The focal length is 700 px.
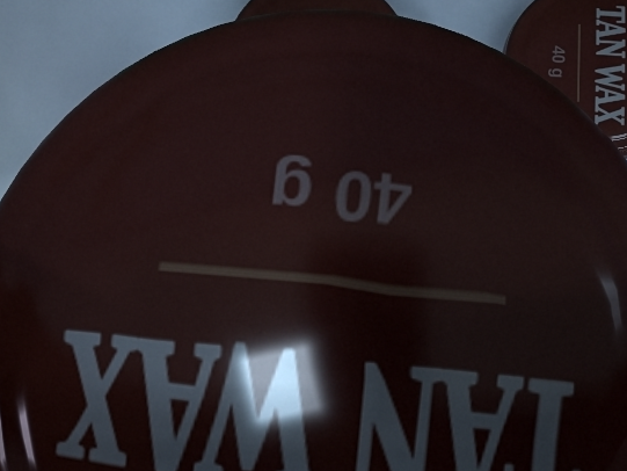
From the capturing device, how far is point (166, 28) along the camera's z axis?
0.268 m

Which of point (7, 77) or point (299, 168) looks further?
point (7, 77)

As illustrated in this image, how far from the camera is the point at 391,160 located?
0.195 ft

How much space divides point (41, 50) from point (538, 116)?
0.249 m

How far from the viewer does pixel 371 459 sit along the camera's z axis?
0.058m

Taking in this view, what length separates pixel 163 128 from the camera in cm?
6.2

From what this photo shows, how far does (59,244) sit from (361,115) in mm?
28

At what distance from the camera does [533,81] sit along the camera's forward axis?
2.37 inches

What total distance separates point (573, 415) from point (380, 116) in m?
0.030

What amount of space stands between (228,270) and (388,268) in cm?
1.3

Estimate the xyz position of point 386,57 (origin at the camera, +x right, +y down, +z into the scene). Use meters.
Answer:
(0.006, -0.016, 0.061)

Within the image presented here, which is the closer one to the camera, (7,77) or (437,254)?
(437,254)

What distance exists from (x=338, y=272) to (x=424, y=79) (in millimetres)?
18

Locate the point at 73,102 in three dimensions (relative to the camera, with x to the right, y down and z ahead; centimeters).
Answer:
(-8.8, -4.9, 26.6)

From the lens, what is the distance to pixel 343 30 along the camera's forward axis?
6.2cm

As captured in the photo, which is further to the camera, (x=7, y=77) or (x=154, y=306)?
(x=7, y=77)

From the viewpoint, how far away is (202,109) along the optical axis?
0.202 ft

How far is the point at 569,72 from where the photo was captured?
0.237 metres

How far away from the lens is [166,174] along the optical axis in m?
0.061

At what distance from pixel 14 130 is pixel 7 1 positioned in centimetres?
5.0

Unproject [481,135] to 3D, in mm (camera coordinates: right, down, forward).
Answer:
(14, -9, 59)
